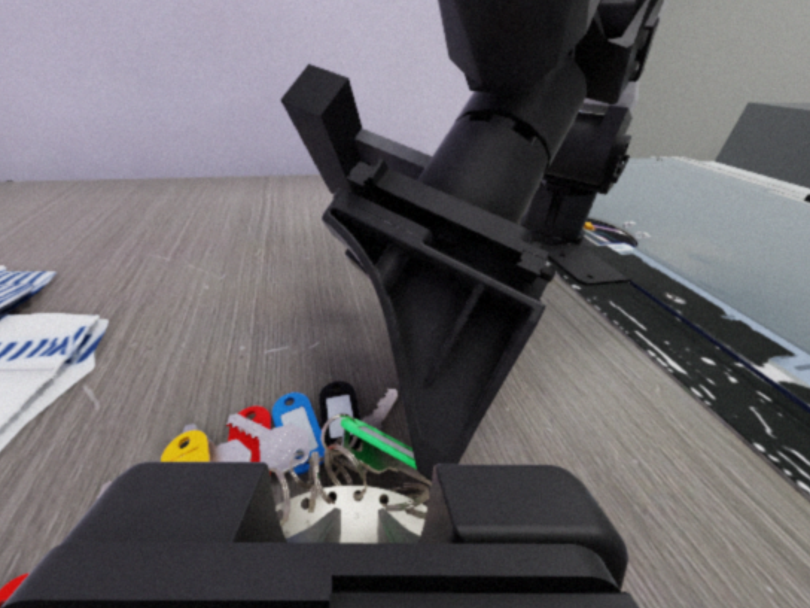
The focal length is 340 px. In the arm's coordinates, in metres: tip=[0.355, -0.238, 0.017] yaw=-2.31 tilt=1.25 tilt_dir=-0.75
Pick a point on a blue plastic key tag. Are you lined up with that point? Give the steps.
Blue plastic key tag: pixel (301, 406)
Spot straight below the gripper: (358, 531)
Offset right in the picture ≈ -0.035 m
Offset up in the picture ≈ 0.065 m
Picture right, in the arm's axes = (cos(yaw), sin(yaw)) = (cos(-2.31), sin(-2.31)) = (-0.674, -0.739)
Picture up, in the arm's axes = (-sin(yaw), cos(yaw)) = (0.739, -0.674)
Move = offset right × picture right + offset up × picture up = -0.035 × (-0.674, -0.739) + 0.065 × (0.739, -0.674) = (0.072, -0.018) m
Goal = tip + move = (0.355, -0.238) + (0.072, -0.018) = (0.427, -0.256) m
Length of the move = √(0.072² + (-0.018)²) = 0.074 m
Lined up (within 0.02 m)? 0.074 ≥ 0.02, so no
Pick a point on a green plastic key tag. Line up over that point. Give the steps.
Green plastic key tag: pixel (356, 426)
Spot straight below the gripper: (358, 531)
Offset right in the picture ≈ -0.002 m
Offset up in the picture ≈ 0.029 m
Picture right, in the arm's axes = (cos(yaw), sin(yaw)) = (cos(-2.31), sin(-2.31)) = (-0.674, -0.739)
Picture up, in the arm's axes = (-sin(yaw), cos(yaw)) = (0.739, -0.674)
Move = offset right × picture right + offset up × picture up = -0.002 × (-0.674, -0.739) + 0.029 × (0.739, -0.674) = (0.023, -0.018) m
Goal = tip + move = (0.355, -0.238) + (0.023, -0.018) = (0.378, -0.256) m
Length of the move = √(0.023² + (-0.018)²) = 0.029 m
Lined up already (within 0.02 m)? 0.029 ≥ 0.02, so no
